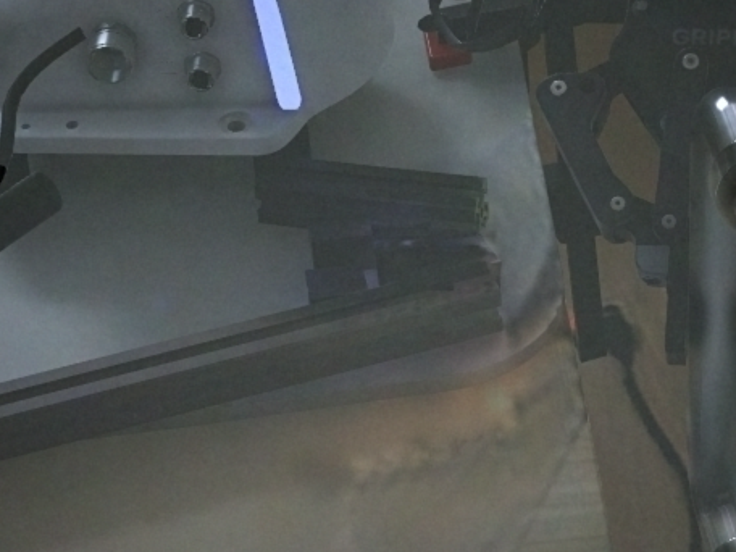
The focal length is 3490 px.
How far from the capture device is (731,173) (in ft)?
3.518

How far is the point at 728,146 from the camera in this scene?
3.537ft

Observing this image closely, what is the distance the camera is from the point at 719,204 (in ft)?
3.542

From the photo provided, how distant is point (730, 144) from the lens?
1.078m

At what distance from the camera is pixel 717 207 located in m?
1.081
